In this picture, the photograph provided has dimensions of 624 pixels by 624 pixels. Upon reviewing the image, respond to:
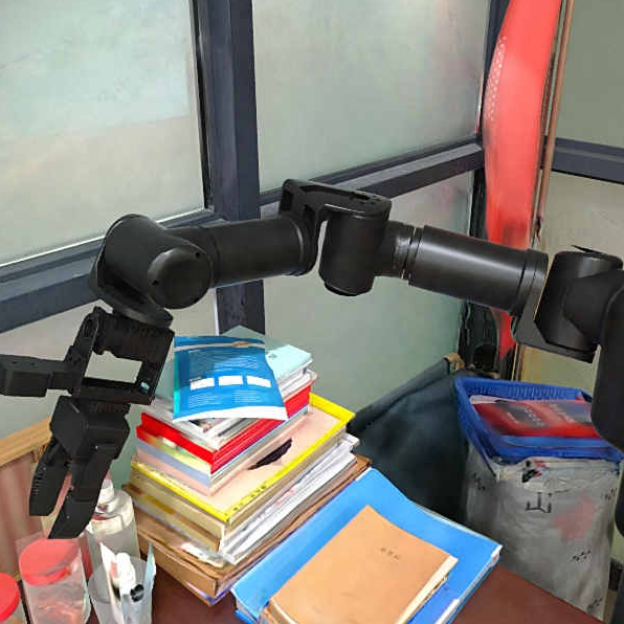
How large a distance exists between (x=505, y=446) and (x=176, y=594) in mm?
846

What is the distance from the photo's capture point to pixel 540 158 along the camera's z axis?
1.60 metres

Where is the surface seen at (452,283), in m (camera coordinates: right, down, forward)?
(0.182, -0.037, 0.905)

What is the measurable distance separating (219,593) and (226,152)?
25.12 inches

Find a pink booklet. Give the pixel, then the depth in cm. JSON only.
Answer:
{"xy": [255, 472], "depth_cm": 99.1}

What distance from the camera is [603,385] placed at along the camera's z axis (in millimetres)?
842

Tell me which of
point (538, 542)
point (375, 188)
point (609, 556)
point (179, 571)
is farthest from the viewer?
point (609, 556)

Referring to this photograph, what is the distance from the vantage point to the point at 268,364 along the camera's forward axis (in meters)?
1.01

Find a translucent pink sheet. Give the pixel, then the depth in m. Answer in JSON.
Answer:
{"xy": [60, 563], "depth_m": 0.850}

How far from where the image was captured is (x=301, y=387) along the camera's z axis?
1.03m

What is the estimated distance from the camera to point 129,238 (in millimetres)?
783

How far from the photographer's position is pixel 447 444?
65.63 inches

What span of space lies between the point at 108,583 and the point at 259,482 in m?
0.22

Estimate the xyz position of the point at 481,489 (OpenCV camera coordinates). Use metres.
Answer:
(0.375, 0.393, 1.553)

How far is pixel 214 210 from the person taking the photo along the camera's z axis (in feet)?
3.74

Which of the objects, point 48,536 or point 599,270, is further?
point 599,270

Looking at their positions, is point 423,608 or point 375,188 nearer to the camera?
point 423,608

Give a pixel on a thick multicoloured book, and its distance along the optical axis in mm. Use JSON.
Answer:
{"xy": [172, 450], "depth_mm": 953}

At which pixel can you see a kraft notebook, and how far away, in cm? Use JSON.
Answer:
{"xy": [352, 605], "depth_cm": 86.3}

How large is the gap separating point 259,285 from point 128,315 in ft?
1.48

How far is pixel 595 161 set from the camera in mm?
1544
